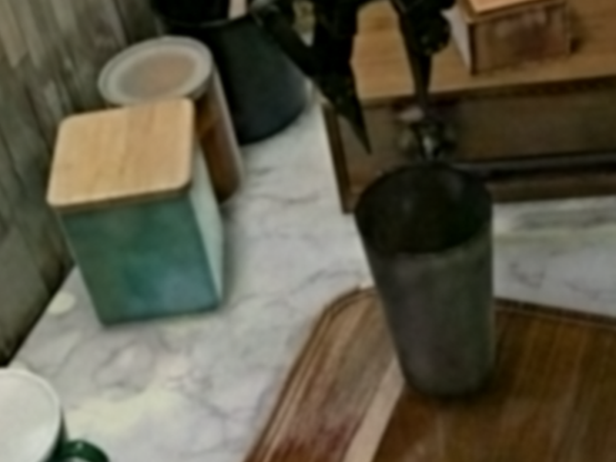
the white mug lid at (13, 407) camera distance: 83.6 cm
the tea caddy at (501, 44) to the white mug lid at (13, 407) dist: 47.0 cm
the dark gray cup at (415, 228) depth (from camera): 85.4 cm
